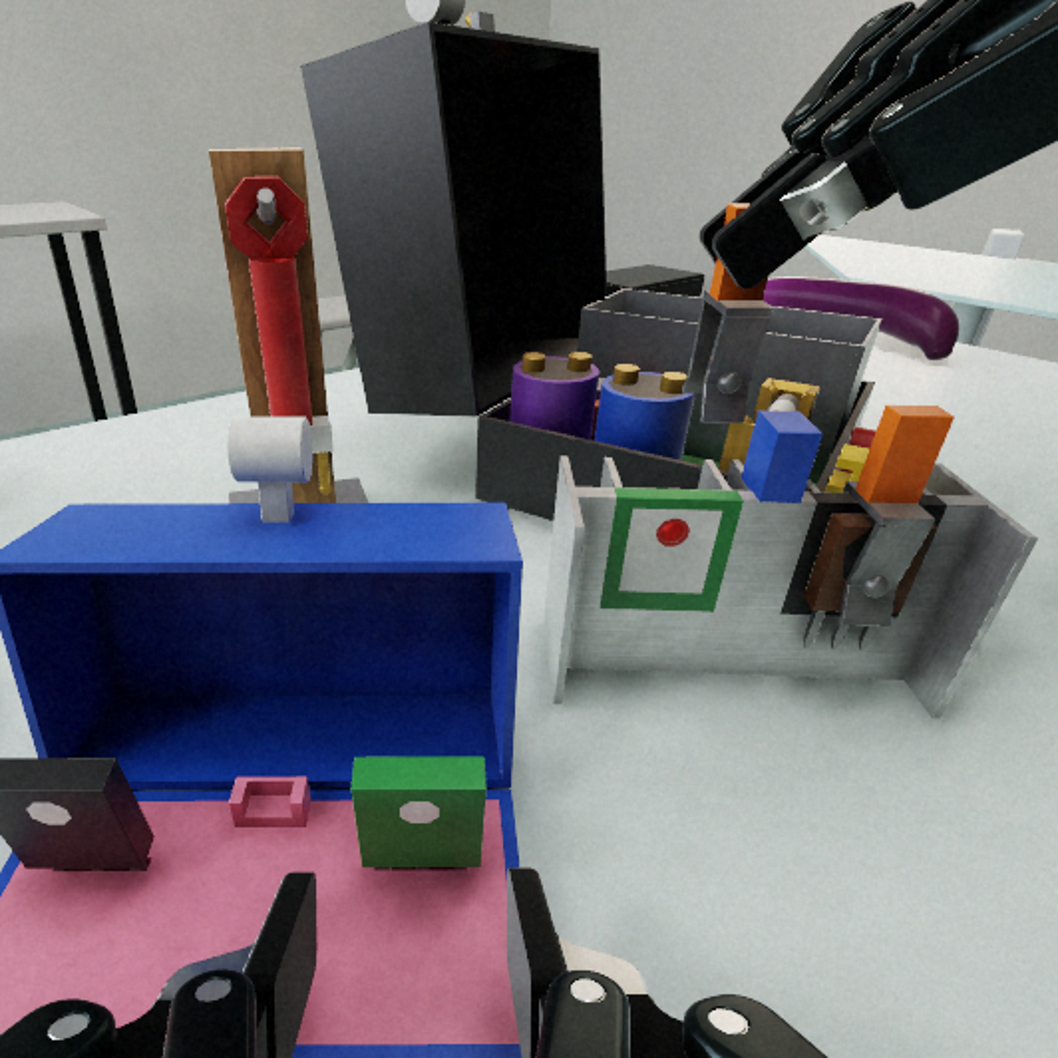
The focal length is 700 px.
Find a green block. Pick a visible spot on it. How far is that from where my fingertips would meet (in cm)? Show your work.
Where the fingertips would meet: at (411, 910), depth: about 15.1 cm
Green block: at (432, 834), depth: about 16.7 cm
Forward = object depth - fingertip depth = 16.7 - 15.1 = 1.6 cm
Right of the fingertips: about 0.4 cm
Down from the fingertips: about -1.0 cm
Total distance = sqrt(forward^2 + right^2 + down^2) = sqrt(1.6^2 + 0.4^2 + (-1.0)^2) = 1.9 cm
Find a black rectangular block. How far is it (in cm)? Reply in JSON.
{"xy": [38, 798], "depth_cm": 15.7}
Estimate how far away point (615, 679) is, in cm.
27.6
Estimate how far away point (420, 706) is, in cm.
23.9
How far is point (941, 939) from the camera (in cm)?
18.9
